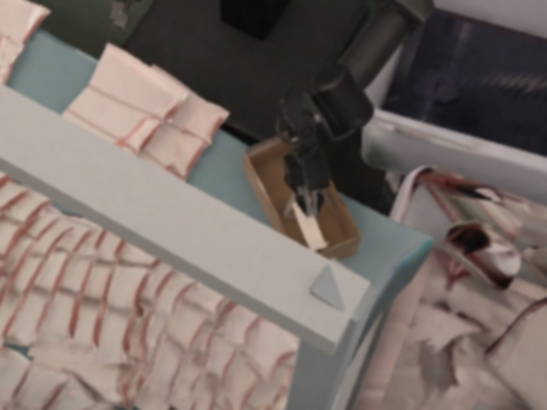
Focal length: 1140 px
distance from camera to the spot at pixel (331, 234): 2.39 meters
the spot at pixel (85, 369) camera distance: 2.24 meters
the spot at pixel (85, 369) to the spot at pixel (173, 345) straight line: 0.18 meters
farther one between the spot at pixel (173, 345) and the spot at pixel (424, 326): The spot at pixel (424, 326)
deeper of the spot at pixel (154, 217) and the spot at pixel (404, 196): The spot at pixel (404, 196)
